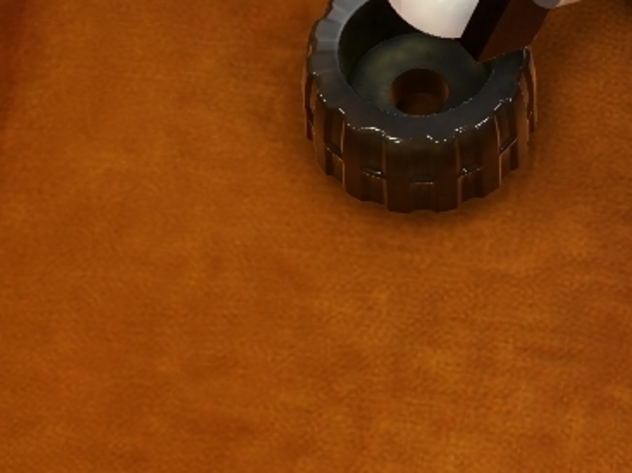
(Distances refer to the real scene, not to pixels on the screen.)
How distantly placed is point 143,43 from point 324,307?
99mm

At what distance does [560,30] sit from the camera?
2.732ft

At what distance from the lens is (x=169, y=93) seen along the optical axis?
0.83m

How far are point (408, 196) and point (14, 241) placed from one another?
10.5cm

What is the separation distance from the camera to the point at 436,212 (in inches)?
31.57

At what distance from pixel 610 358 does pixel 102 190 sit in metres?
0.14

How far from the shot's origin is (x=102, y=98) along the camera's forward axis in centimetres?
83.3

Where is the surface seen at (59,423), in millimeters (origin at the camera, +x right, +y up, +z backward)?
(-65, -47, -782)

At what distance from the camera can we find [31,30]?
33.38 inches

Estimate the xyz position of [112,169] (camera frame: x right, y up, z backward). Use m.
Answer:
(-0.054, 0.018, -0.821)

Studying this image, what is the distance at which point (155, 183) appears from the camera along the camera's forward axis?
32.16 inches

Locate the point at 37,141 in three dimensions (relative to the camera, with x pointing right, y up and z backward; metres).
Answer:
(-0.075, 0.025, -0.829)

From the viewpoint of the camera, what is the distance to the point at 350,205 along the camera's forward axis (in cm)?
80.8

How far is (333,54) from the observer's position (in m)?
0.79

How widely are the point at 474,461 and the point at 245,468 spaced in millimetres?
57

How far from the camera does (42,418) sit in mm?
784
